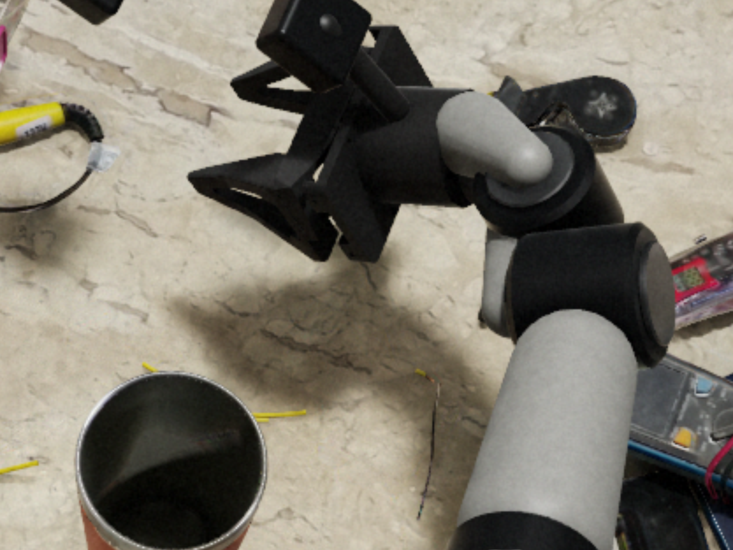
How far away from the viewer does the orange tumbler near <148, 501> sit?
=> roughly 108.1 cm
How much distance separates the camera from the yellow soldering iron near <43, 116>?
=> roughly 116.8 cm
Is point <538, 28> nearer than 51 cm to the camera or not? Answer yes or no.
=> no
